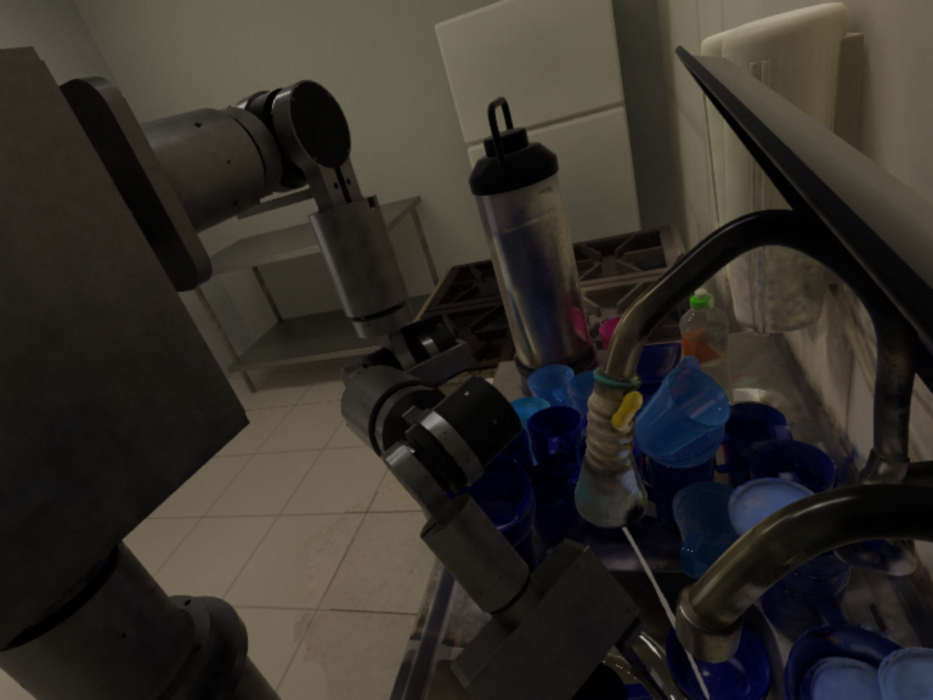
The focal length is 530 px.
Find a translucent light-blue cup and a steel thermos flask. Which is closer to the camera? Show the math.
Translucent light-blue cup: pixel (699, 405), depth ~ 63.9 cm
Steel thermos flask: pixel (539, 326), depth ~ 94.5 cm
Depths: 63.9 < 94.5
Closer to the camera: translucent light-blue cup
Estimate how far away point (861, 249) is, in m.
0.089
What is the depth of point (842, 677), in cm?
45.8
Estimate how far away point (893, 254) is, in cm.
8.3
